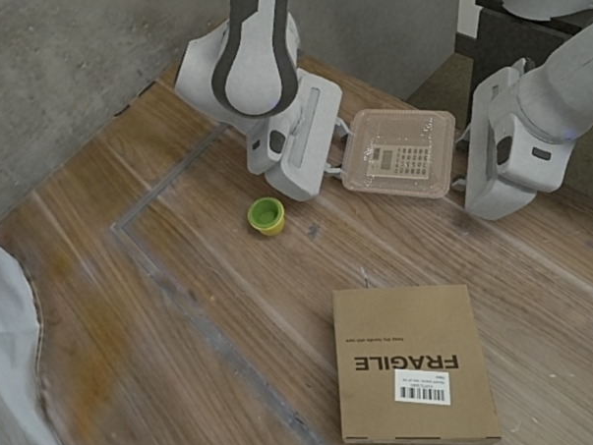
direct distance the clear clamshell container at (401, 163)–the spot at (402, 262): 13.5 centimetres
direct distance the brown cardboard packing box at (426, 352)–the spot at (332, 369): 14.1 centimetres
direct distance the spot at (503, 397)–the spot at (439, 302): 13.3 centimetres
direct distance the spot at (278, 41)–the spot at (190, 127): 42.5 centimetres
